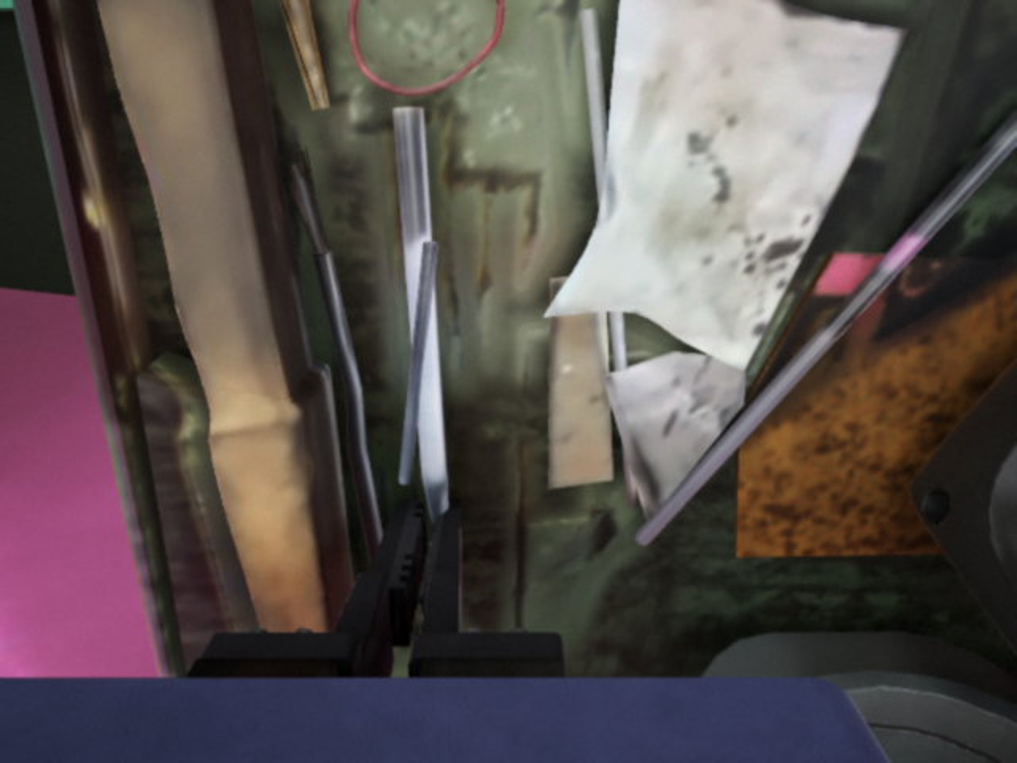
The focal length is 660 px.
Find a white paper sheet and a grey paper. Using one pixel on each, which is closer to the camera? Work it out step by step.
White paper sheet: at (731, 237), depth ≈ 15.2 cm
Grey paper: at (663, 414), depth ≈ 17.4 cm
Compare the depths: 15.2 < 17.4
Closer: white paper sheet
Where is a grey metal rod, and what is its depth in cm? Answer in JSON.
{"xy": [412, 167], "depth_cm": 14.1}
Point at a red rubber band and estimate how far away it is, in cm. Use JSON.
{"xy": [479, 56], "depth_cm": 13.9}
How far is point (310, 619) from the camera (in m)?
0.172
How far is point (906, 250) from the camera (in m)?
0.152
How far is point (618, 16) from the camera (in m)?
0.131
